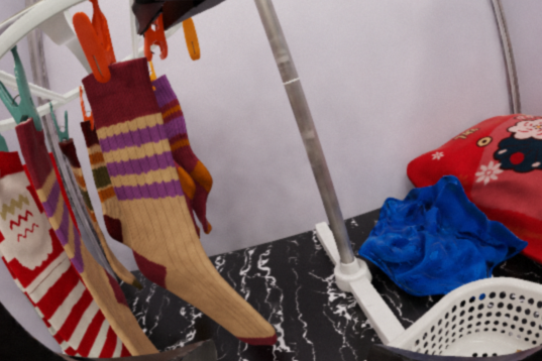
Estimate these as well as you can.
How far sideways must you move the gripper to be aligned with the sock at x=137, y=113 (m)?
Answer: 0.113 meters left
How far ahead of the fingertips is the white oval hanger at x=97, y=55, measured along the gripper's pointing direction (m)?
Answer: 0.094 meters
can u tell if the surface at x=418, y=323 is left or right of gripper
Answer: Right
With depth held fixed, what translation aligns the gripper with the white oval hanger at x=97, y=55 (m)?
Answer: 0.140 meters left, 0.133 meters up
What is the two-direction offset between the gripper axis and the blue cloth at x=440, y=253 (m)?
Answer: 0.211 meters right, 0.113 meters down
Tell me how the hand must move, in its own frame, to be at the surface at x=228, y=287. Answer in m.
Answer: 0.054 meters left, 0.059 meters down, 0.108 meters forward
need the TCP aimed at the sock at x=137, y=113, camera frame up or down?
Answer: Up
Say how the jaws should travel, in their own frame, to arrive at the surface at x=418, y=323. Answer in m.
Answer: 0.122 meters right, 0.106 meters down, 0.096 meters forward
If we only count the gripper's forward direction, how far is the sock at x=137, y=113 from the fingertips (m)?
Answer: 0.107 meters
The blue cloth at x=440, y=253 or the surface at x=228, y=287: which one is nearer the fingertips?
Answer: The surface at x=228, y=287
